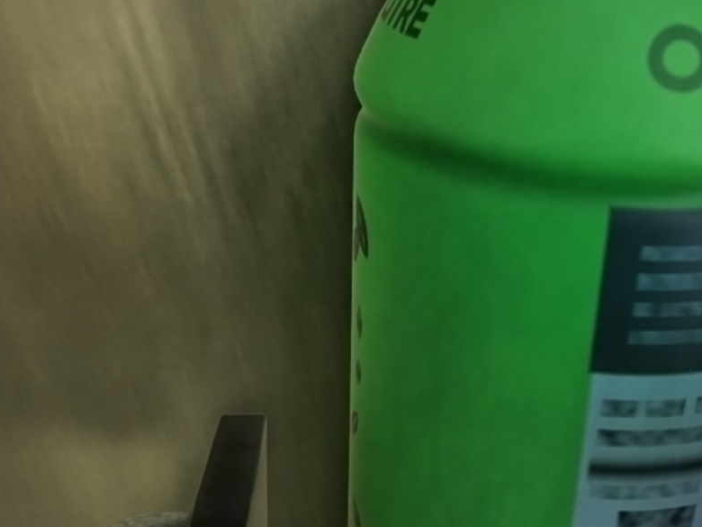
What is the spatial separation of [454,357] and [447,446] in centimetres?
1.3

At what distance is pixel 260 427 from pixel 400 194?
0.047 m

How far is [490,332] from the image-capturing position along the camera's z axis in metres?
0.119

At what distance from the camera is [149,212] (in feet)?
0.532

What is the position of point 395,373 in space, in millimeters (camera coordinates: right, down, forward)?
(6, 15, 132)

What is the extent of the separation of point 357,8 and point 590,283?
6.7cm

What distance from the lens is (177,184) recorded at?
0.529 ft

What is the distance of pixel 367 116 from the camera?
13.1 centimetres

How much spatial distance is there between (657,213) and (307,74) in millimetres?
70

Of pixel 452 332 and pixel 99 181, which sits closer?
pixel 452 332

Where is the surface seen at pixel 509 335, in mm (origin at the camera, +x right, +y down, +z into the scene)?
(19, 8, 118)

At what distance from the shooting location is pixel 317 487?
7.64 inches

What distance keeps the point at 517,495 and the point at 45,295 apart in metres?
0.084

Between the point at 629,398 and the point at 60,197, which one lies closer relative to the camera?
the point at 629,398

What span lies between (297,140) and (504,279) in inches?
2.33

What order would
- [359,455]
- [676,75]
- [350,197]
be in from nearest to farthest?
[676,75] → [359,455] → [350,197]

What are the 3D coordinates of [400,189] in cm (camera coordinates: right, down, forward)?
(0.6, -0.9, 12.2)

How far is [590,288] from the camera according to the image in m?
0.112

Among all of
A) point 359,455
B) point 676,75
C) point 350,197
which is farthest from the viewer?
point 350,197

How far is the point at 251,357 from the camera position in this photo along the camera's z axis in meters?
0.178

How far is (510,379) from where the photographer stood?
12.0cm

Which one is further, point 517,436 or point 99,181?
point 99,181

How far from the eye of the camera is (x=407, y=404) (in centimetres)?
13.2
